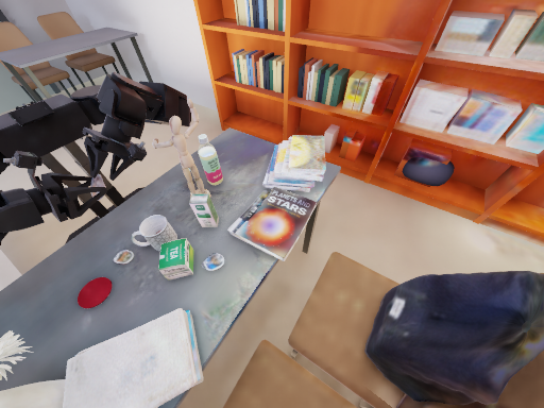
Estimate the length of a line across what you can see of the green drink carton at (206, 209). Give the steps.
Physical span ≈ 6.4 cm
Edges: (195, 214), (214, 206)
Span in the image = sqrt((214 - 195)^2 + (214 - 206)^2) = 21 px
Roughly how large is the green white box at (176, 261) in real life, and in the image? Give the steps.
Physical span ≈ 10.4 cm
Edges: (172, 241), (180, 277)
Span in the image = sqrt((180 - 172)^2 + (277 - 241)^2) = 37 px
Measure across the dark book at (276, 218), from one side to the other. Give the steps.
Physical span ≈ 17.1 cm
Edges: (257, 208), (301, 233)
Span in the image = sqrt((301 - 257)^2 + (233 - 208)^2) = 51 px
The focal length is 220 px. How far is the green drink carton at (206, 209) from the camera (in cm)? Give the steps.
Depth = focal length * physical span / span in the image = 220 * 6.4 / 21 = 67.0 cm
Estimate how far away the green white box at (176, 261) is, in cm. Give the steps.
Depth = focal length * physical span / span in the image = 220 * 10.4 / 37 = 61.8 cm
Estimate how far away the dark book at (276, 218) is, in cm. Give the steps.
Depth = focal length * physical span / span in the image = 220 * 17.1 / 51 = 73.8 cm
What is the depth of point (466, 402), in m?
0.486
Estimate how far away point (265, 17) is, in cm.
152.9
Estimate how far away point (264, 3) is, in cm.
147.6
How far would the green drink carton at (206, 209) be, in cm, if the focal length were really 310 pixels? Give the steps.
Depth = focal length * physical span / span in the image = 310 * 6.4 / 21 = 94.5 cm
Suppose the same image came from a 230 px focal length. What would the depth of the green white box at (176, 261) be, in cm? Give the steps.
Depth = focal length * physical span / span in the image = 230 * 10.4 / 37 = 64.6 cm
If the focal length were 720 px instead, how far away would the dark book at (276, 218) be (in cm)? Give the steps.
Depth = focal length * physical span / span in the image = 720 * 17.1 / 51 = 241.4 cm
